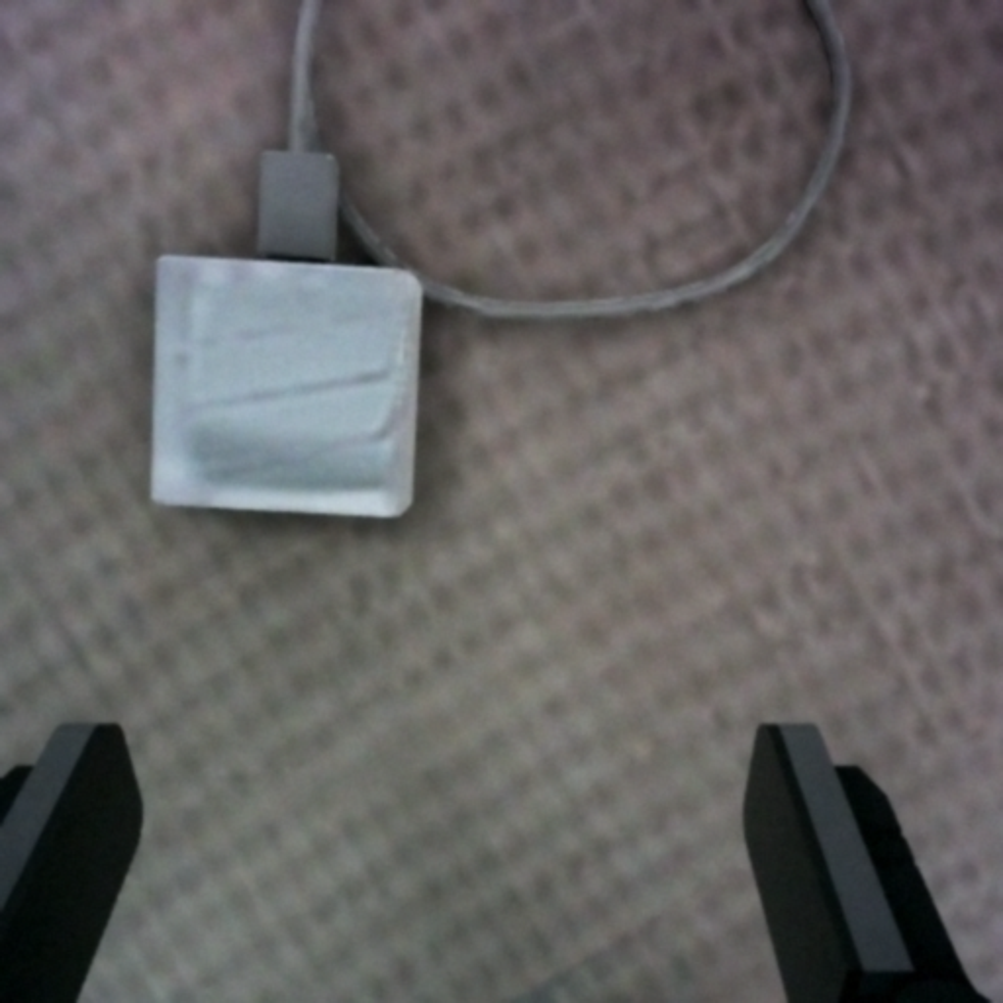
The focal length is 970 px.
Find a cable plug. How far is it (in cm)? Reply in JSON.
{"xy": [288, 175], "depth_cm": 19.8}
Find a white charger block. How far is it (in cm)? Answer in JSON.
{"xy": [285, 412], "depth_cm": 19.2}
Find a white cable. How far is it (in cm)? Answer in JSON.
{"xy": [480, 306], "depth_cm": 21.4}
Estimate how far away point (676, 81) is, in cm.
21.3
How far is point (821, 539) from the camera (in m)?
0.223
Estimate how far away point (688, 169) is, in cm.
21.5
